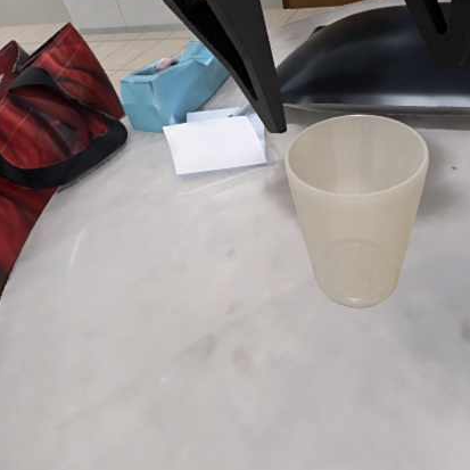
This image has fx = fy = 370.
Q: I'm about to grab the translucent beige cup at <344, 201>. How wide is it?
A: Roughly 6.1 centimetres.
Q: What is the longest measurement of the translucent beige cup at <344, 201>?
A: Roughly 11.0 centimetres.
